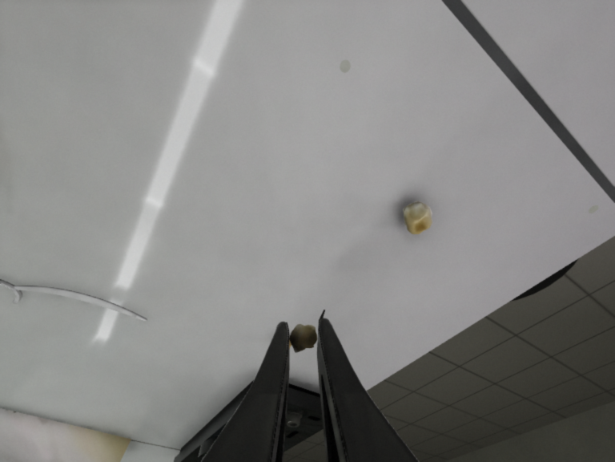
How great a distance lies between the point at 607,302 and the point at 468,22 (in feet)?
6.521

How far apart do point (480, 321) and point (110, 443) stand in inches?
63.77

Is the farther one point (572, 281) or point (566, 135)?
point (572, 281)

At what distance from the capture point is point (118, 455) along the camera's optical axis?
0.747 feet

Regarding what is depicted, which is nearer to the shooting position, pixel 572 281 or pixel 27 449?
pixel 27 449

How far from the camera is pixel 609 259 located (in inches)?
43.14

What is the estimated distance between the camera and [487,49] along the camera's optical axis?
0.077 meters

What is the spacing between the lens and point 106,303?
13.4cm

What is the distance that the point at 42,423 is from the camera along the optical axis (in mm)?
212

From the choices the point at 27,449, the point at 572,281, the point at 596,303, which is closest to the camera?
the point at 27,449

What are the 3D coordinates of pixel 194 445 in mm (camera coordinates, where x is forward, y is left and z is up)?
(215, 103, -196)

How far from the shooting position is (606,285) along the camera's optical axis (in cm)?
118.4

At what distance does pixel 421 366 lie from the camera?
1.559 meters

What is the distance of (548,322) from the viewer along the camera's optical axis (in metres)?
1.331

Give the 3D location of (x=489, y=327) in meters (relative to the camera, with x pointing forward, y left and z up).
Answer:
(1.350, -1.045, -0.553)

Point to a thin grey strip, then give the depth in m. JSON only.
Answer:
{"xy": [54, 291], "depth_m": 0.129}

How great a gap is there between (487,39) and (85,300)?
217mm

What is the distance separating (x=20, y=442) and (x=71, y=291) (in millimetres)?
195
